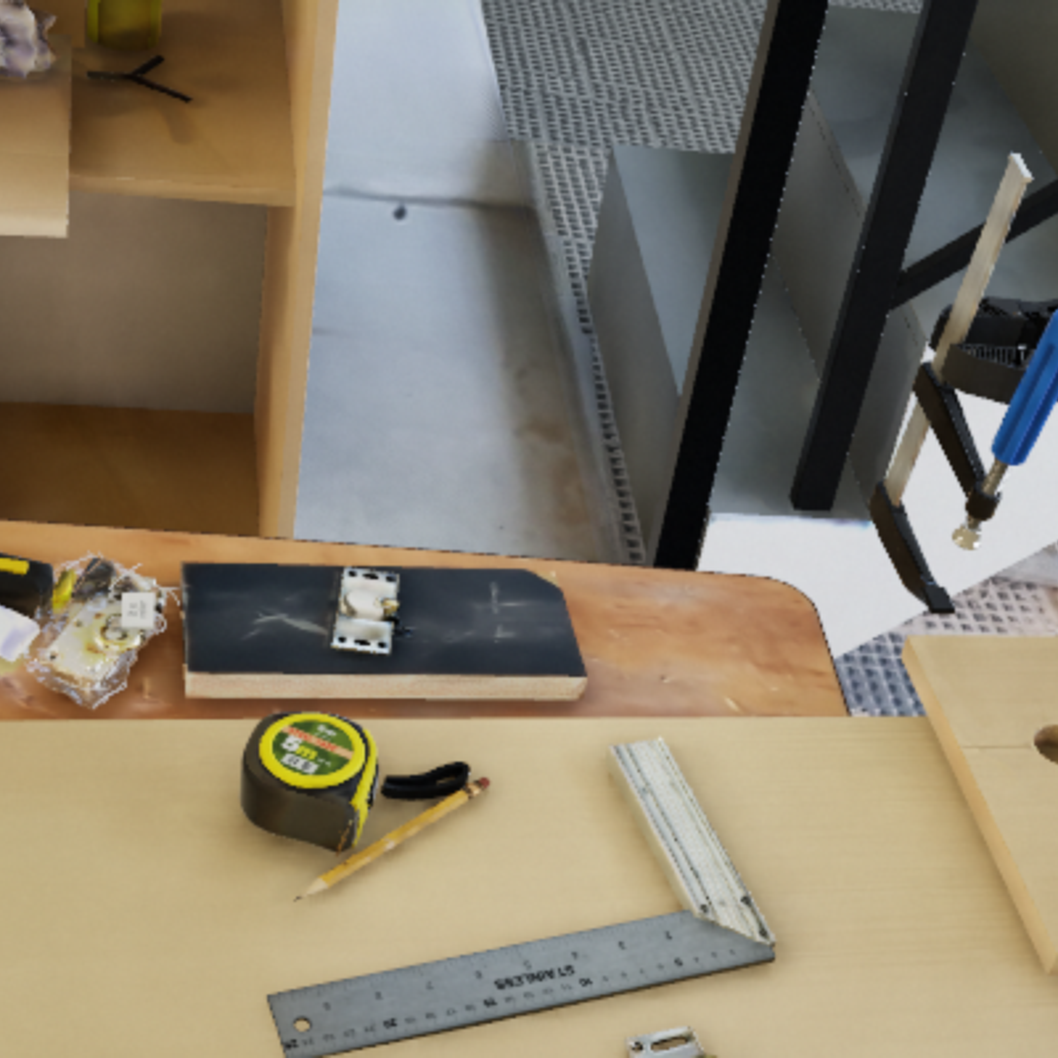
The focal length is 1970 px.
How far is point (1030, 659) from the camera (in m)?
1.217
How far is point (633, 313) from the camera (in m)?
2.745
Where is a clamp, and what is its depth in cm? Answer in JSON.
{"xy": [958, 443], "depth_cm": 120.2}
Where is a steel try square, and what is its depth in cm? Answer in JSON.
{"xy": [530, 987], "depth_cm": 96.8}
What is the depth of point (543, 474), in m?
2.693
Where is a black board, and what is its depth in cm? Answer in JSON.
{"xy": [242, 604], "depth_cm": 117.2}
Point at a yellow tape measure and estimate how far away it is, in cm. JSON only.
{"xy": [292, 765], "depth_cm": 101.1}
